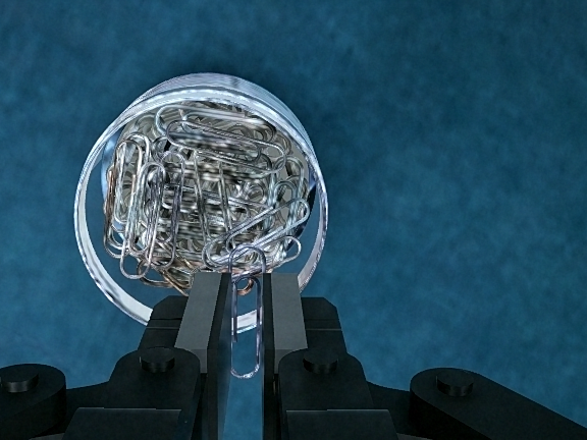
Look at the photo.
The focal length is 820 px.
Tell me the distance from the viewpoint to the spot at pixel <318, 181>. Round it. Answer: 7 inches
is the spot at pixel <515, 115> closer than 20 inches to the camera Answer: yep
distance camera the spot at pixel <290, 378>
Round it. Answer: 4 inches
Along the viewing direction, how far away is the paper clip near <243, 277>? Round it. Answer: 6 inches
